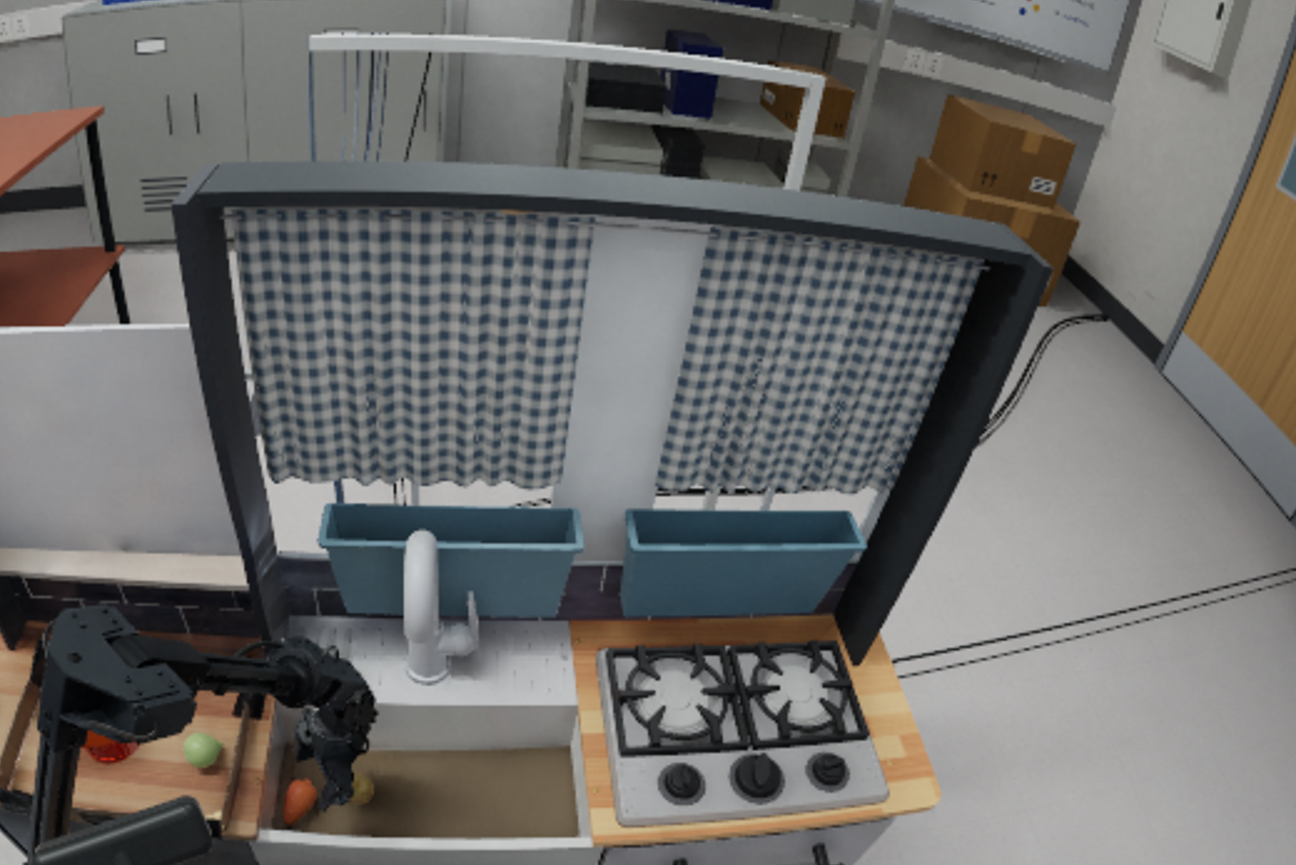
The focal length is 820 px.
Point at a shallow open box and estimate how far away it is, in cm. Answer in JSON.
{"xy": [31, 686], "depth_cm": 74.0}
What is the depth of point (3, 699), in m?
0.739
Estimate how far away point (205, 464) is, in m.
0.697
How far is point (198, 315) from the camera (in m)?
0.555
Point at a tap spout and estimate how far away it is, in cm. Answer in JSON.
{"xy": [417, 582], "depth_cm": 67.3}
